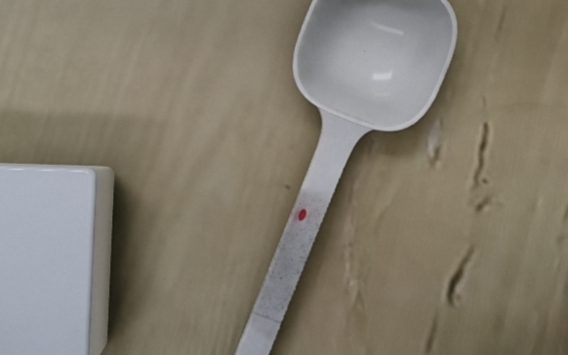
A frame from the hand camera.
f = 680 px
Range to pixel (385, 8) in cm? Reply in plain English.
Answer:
Roughly 20.5cm from the viewpoint.
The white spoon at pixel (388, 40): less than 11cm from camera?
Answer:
No
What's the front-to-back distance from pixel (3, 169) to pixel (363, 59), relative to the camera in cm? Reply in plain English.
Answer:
Approximately 3.5cm.
